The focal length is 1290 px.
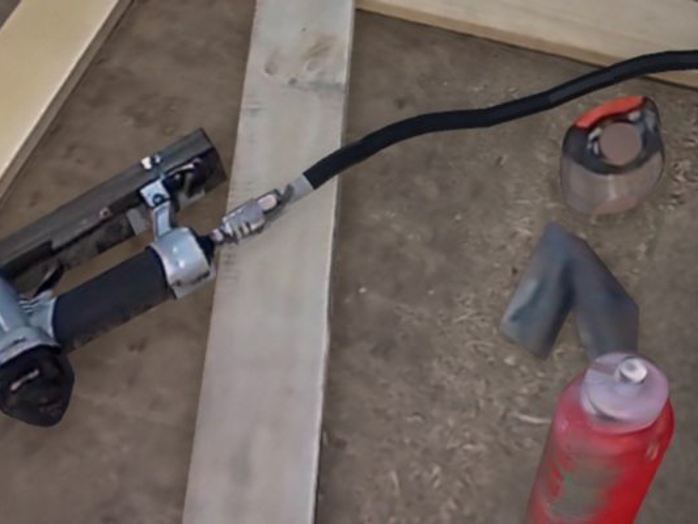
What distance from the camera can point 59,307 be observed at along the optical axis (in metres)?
0.849

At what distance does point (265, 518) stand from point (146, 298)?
6.84 inches

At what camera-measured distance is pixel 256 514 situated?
78.5cm

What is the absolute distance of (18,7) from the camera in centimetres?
105.8

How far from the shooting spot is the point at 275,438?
81.4cm

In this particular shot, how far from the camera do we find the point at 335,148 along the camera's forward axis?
94.8 centimetres

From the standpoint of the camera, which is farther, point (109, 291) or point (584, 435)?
point (109, 291)

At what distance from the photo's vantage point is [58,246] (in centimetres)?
89.7

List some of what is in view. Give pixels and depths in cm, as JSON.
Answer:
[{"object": "dark grey strips", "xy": [587, 282], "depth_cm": 88.2}, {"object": "red bottle", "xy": [610, 449], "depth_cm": 65.4}, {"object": "tape measure", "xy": [608, 181], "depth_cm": 89.2}, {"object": "small nail gun", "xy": [21, 330], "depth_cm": 83.3}]

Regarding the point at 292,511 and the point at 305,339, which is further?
the point at 305,339

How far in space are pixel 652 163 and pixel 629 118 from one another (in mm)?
43

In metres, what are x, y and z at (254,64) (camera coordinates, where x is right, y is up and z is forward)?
(-0.073, 0.153, 1.002)

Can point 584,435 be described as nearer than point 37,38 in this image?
Yes

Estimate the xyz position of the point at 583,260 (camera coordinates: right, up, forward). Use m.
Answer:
(0.163, 0.001, 0.893)

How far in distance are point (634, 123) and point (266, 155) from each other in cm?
26.8

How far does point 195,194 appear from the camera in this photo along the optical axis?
36.82 inches

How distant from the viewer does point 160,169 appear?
918mm

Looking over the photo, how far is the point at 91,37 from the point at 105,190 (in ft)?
0.585
